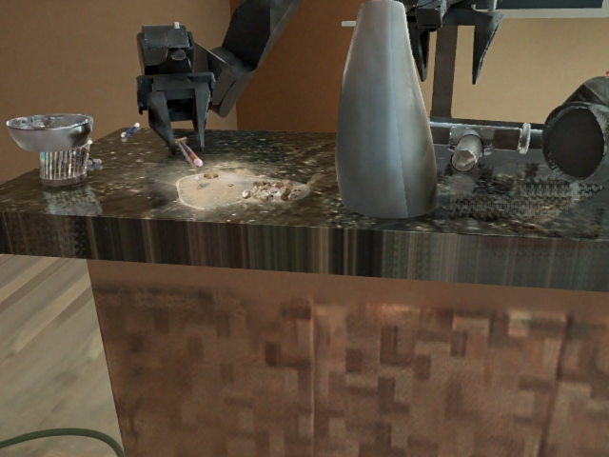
deeper of the gray tapered cylinder at (375, 120) and the floor nozzle at (489, 138) = the floor nozzle
deeper of the vacuum filter at (42, 127) and the spot at (226, 60) = the spot at (226, 60)
deeper of the spot at (593, 140) and the spot at (245, 69) = the spot at (245, 69)
